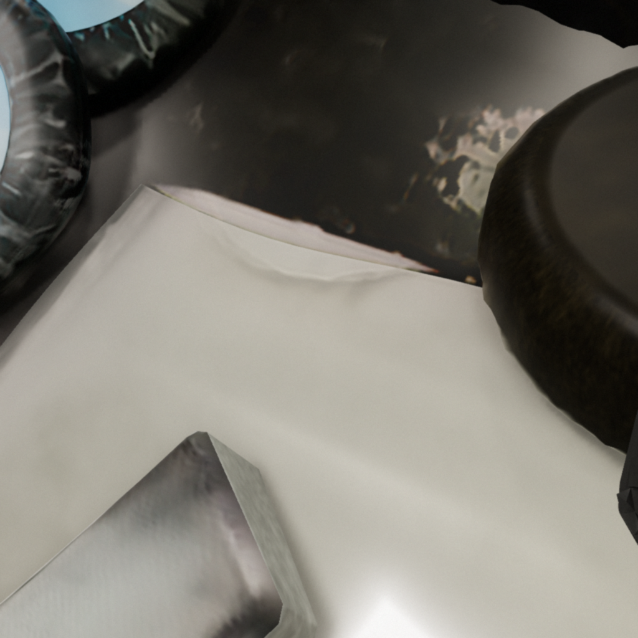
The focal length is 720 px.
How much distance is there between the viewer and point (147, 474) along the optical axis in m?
0.27

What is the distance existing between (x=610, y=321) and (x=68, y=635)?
214 mm

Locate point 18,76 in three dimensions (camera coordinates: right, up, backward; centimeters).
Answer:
(-15.7, 12.6, -37.3)

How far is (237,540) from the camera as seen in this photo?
24.1 cm

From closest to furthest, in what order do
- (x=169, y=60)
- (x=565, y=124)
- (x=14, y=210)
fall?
(x=565, y=124), (x=14, y=210), (x=169, y=60)

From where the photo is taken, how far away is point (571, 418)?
256 mm

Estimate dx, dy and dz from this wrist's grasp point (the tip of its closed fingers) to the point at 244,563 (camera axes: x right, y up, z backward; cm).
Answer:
(-1.9, -6.4, -13.9)

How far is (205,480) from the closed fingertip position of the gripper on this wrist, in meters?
0.17

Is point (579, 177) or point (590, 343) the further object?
point (579, 177)

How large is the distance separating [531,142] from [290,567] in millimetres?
187

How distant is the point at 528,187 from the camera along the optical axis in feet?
0.87

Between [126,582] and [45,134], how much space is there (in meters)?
0.23

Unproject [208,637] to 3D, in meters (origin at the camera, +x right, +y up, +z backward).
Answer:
(-0.036, -0.102, -0.230)

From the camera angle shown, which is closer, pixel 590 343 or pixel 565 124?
pixel 590 343

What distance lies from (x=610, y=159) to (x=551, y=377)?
0.08m

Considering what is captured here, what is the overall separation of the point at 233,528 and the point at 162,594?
0.108 ft

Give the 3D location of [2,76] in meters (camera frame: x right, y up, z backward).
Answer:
(-0.165, 0.126, -0.372)

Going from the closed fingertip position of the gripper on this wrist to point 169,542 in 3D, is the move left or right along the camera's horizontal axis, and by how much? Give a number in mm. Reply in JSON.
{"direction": "left", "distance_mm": 46}

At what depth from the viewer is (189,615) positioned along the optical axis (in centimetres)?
23.6

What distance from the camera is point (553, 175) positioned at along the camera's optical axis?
26.5 cm

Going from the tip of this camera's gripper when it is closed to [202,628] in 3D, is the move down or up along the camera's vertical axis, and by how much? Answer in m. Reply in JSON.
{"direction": "down", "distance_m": 0.083}

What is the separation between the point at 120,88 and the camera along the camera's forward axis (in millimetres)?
439

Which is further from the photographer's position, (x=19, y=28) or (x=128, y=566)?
(x=19, y=28)

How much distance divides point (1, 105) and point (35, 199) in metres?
0.05

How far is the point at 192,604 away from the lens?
237mm

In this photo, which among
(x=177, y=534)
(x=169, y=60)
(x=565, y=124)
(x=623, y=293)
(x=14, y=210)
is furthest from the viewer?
(x=169, y=60)

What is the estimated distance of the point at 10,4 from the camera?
1.233 feet
